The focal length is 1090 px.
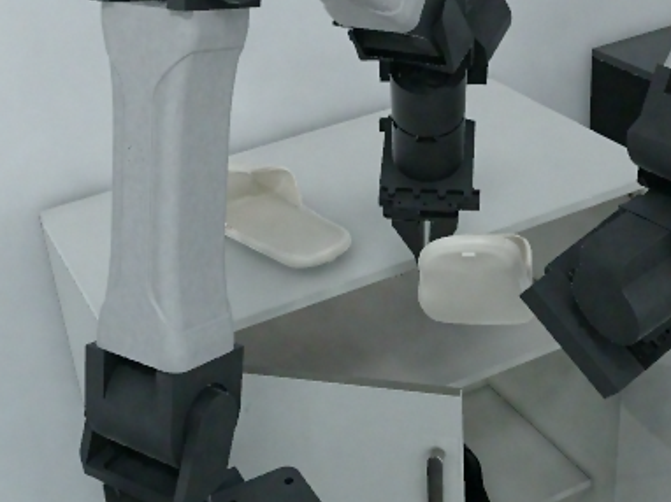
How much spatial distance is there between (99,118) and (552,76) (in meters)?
0.616

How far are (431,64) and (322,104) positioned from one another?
0.542 meters

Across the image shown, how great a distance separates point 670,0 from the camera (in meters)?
1.489

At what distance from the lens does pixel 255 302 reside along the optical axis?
3.244 ft

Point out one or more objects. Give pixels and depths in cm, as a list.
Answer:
- white slipper (473, 295): 91.3 cm

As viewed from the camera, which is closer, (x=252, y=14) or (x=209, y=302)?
(x=209, y=302)

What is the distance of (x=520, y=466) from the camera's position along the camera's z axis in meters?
1.477

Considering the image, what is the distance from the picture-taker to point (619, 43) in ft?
4.784

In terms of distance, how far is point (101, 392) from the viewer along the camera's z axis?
0.613 metres

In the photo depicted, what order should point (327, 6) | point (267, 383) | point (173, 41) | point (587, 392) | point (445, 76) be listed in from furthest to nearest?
point (587, 392), point (267, 383), point (445, 76), point (327, 6), point (173, 41)

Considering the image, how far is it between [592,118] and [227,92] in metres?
1.009

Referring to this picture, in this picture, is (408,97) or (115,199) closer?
(115,199)

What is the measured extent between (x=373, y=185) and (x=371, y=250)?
0.134m

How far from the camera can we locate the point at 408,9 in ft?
2.320

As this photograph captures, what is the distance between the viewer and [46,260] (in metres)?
1.227

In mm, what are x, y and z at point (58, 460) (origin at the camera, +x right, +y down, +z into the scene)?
(-345, 261, 1351)

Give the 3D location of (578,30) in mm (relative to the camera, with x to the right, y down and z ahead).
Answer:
(320, -290, 1438)

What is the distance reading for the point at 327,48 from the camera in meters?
1.277
